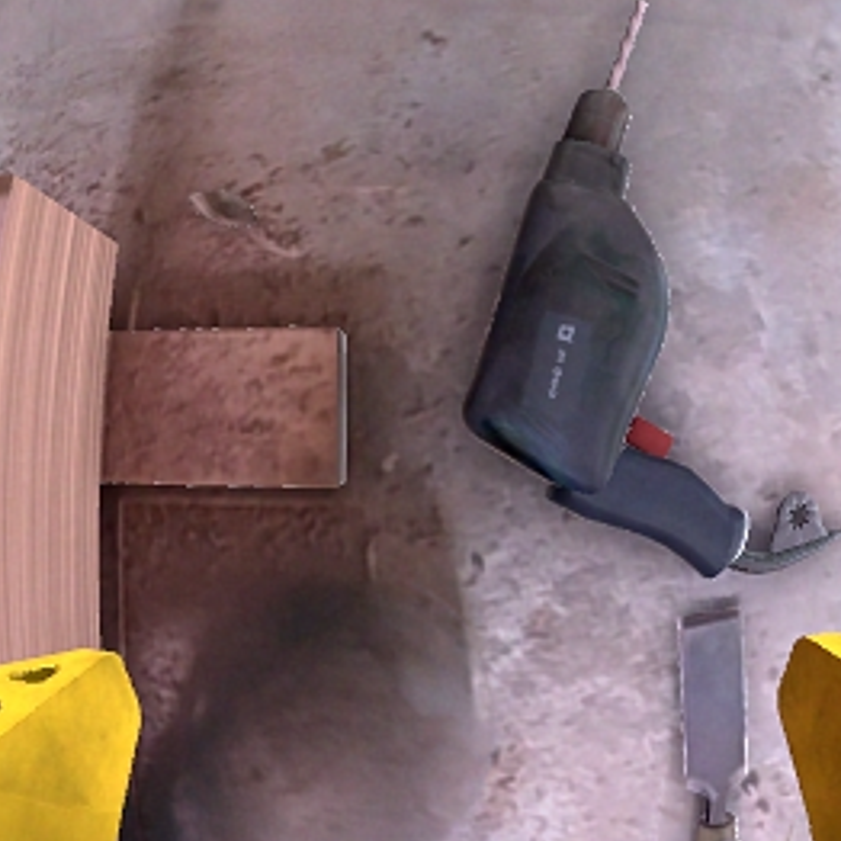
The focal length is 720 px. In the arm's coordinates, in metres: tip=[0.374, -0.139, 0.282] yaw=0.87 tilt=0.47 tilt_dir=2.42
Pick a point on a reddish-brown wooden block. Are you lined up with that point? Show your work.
Reddish-brown wooden block: pixel (219, 386)
Going straight down, the gripper lands at: (442, 504)
Gap right in the picture ≈ -0.114 m
Gap up in the picture ≈ 0.064 m
Picture right, in the arm's axes = (cos(yaw), sin(yaw)) = (cos(0.87), sin(0.87)) = (0.645, 0.764)
Picture up, in the arm's axes = (-sin(yaw), cos(yaw)) = (-0.764, 0.645)
Move = gap right * picture right + gap up * picture up = -0.114 * (0.645, 0.764) + 0.064 * (-0.764, 0.645) = (-0.122, -0.046) m
Target = tip + move = (0.374, -0.139) + (-0.122, -0.046) = (0.252, -0.185) m
Length of the move = sqrt((-0.122)^2 + (-0.046)^2) = 0.130 m
Lined up (within 0.02 m)? 0.130 >= 0.02, so no
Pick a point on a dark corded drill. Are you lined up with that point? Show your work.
Dark corded drill: pixel (608, 300)
Going straight down, the gripper lands at: (442, 504)
Gap right in the picture ≈ 0.082 m
Gap up in the picture ≈ 0.100 m
Picture right, in the arm's axes = (cos(yaw), sin(yaw)) = (cos(0.87), sin(0.87)) = (0.645, 0.764)
Picture up, in the arm's axes = (-sin(yaw), cos(yaw)) = (-0.764, 0.645)
Move = gap right * picture right + gap up * picture up = 0.082 * (0.645, 0.764) + 0.100 * (-0.764, 0.645) = (-0.024, 0.127) m
Target = tip + move = (0.374, -0.139) + (-0.024, 0.127) = (0.350, -0.012) m
Length of the move = sqrt((-0.024)^2 + 0.127^2) = 0.129 m
Lined up (within 0.02 m)? 0.129 >= 0.02, so no
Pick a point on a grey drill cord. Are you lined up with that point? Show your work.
Grey drill cord: pixel (816, 540)
Going straight down, the gripper lands at: (442, 504)
Gap right in the picture ≈ 0.220 m
Gap up in the picture ≈ -0.031 m
Picture right, in the arm's axes = (cos(yaw), sin(yaw)) = (cos(0.87), sin(0.87)) = (0.645, 0.764)
Picture up, in the arm's axes = (-sin(yaw), cos(yaw)) = (-0.764, 0.645)
Move = gap right * picture right + gap up * picture up = 0.220 * (0.645, 0.764) + (-0.031) * (-0.764, 0.645) = (0.166, 0.148) m
Target = tip + move = (0.374, -0.139) + (0.166, 0.148) = (0.540, 0.009) m
Length of the move = sqrt(0.166^2 + 0.148^2) = 0.222 m
Lined up (within 0.02 m)? 0.222 >= 0.02, so no
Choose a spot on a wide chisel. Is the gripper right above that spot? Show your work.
Wide chisel: pixel (710, 672)
Going straight down, the gripper lands at: (442, 504)
Gap right in the picture ≈ 0.153 m
Gap up in the picture ≈ -0.104 m
Picture right, in the arm's axes = (cos(yaw), sin(yaw)) = (cos(0.87), sin(0.87)) = (0.645, 0.764)
Picture up, in the arm's axes = (-sin(yaw), cos(yaw)) = (-0.764, 0.645)
Move = gap right * picture right + gap up * picture up = 0.153 * (0.645, 0.764) + (-0.104) * (-0.764, 0.645) = (0.178, 0.050) m
Target = tip + move = (0.374, -0.139) + (0.178, 0.050) = (0.552, -0.089) m
Length of the move = sqrt(0.178^2 + 0.050^2) = 0.185 m
Lined up (within 0.02 m)? 0.185 >= 0.02, so no
